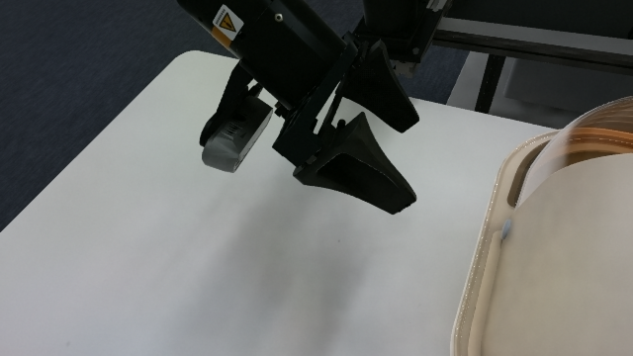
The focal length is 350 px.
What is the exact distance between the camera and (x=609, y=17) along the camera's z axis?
49.4cm

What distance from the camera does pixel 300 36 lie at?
0.695 ft

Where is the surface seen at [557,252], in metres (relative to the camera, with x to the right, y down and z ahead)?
(0.109, 0.034, 0.157)

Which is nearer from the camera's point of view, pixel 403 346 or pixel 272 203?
pixel 403 346

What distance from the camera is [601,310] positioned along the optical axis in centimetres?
13.5

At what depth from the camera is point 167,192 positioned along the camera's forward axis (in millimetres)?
512

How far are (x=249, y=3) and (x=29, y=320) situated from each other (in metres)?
0.486

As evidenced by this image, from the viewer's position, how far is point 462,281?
1.211ft

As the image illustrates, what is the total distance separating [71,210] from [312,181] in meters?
0.486

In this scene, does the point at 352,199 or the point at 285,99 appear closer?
the point at 285,99

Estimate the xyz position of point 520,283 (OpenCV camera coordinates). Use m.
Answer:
(0.104, 0.054, 0.177)

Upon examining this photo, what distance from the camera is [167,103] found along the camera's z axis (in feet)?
2.056

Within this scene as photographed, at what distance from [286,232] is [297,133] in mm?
276

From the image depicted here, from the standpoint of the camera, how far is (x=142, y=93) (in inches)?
25.86

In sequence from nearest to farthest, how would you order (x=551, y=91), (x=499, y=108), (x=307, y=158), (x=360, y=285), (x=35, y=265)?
1. (x=307, y=158)
2. (x=360, y=285)
3. (x=35, y=265)
4. (x=551, y=91)
5. (x=499, y=108)

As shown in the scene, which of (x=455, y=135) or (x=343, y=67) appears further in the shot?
(x=455, y=135)

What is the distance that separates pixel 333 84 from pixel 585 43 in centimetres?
42.2

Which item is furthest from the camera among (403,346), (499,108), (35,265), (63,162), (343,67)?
(63,162)

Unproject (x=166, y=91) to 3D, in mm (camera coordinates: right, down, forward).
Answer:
(-277, -160, 647)

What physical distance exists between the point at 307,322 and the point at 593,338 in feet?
0.925

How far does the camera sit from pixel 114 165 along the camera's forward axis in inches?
22.18

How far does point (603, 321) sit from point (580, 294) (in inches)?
0.47

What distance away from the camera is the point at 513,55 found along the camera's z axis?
1.634 ft
